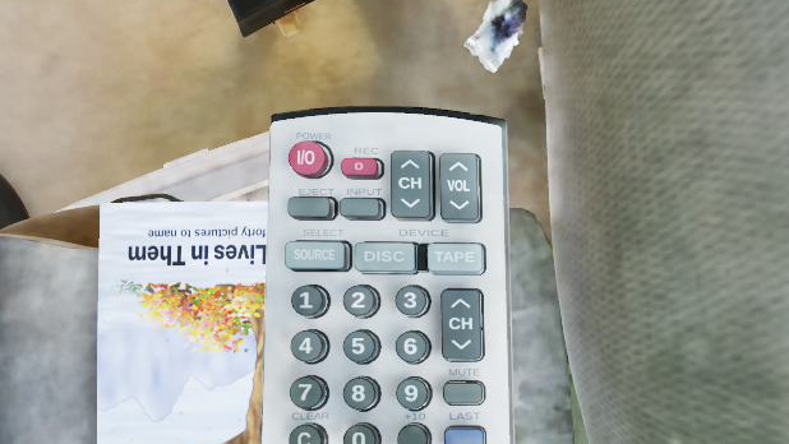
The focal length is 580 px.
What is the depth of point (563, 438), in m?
0.241
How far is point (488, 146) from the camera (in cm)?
12.2
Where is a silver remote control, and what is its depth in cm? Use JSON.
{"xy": [430, 195], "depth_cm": 11.8}
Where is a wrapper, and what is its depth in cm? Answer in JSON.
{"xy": [501, 18], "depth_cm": 78.9}
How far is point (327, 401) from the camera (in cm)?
11.3
